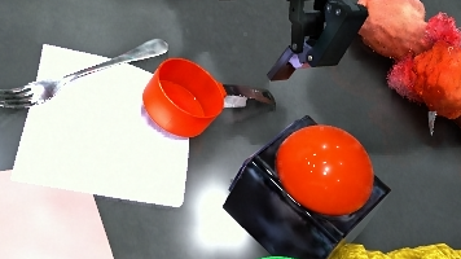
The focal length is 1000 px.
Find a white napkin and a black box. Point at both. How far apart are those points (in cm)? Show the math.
White napkin: pixel (78, 128), depth ≈ 92.2 cm
Black box: pixel (299, 175), depth ≈ 85.4 cm
Gap across the image ≈ 20.5 cm
Depth gap = 92.2 − 85.4 = 6.8 cm
Total distance = √(gap across the image² + depth gap²) = √(20.5² + 6.8²) = 21.6 cm
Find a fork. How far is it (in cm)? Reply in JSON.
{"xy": [51, 88], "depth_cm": 93.9}
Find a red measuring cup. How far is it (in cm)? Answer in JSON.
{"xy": [174, 108], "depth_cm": 92.2}
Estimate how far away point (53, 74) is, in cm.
95.5
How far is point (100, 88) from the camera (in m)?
0.963
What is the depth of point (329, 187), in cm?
84.9
